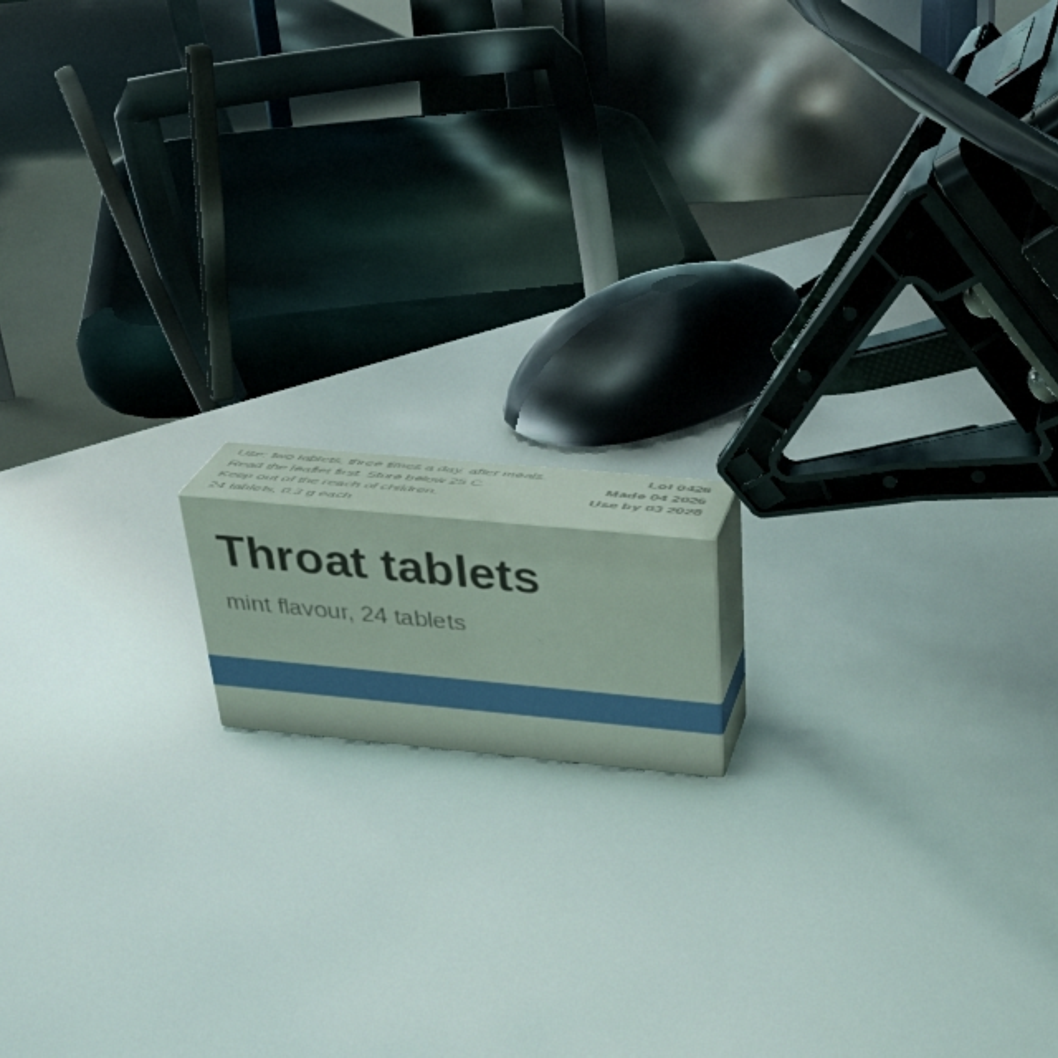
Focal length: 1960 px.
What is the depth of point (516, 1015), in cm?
37.1
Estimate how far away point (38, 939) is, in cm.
39.0
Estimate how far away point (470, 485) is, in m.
0.423
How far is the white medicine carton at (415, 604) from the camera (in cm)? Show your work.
True size ≈ 12.2 cm
Edge pixels: (195, 587), (743, 630)
Size in pixels = √((743 - 195)² + (630 - 587)²) = 550 px
Depth = focal length · true size / size in pixels = 1960 · 12.2 / 550 = 43.5 cm
